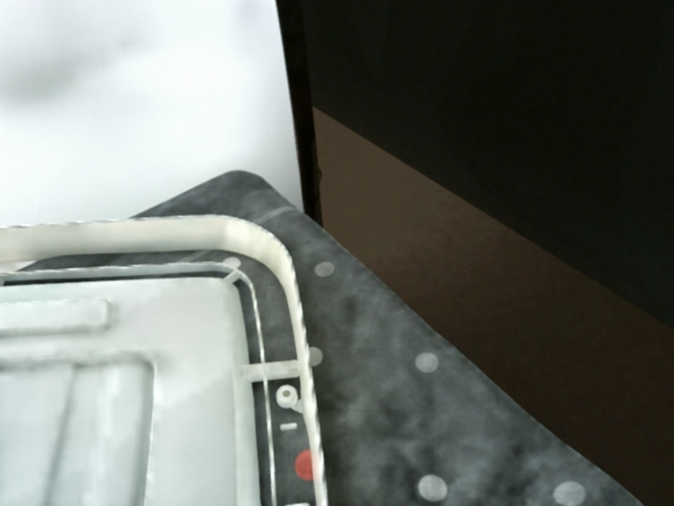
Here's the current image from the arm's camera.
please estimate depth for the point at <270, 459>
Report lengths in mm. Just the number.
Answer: 194
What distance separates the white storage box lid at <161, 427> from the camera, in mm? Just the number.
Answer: 201
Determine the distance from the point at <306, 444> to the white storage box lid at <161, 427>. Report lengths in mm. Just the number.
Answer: 53
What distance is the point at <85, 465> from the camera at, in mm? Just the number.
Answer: 197
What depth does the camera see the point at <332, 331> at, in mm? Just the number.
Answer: 238
